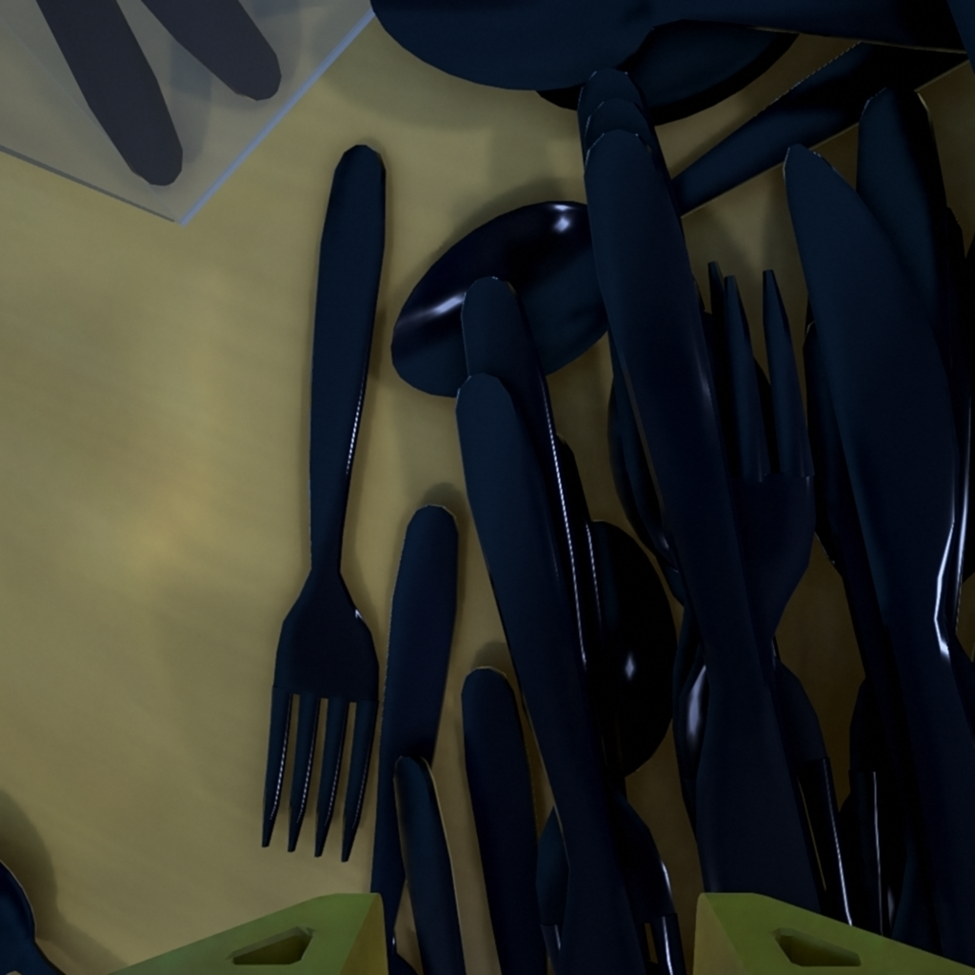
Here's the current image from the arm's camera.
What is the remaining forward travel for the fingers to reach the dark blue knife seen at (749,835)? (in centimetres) 5.8 cm.
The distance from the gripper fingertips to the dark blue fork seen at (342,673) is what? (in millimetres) 123 mm.
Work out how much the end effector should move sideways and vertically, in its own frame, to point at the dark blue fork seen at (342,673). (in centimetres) Left 3.6 cm and down 4.3 cm.
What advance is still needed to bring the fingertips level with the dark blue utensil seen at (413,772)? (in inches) 3.6 in.
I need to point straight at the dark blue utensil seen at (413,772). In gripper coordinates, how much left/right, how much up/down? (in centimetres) Left 2.0 cm and down 5.5 cm.
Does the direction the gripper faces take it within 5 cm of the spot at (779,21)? No.
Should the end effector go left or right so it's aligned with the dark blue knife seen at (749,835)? Right.
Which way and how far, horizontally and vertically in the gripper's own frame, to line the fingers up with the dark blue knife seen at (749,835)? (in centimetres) Right 3.6 cm and down 3.9 cm.
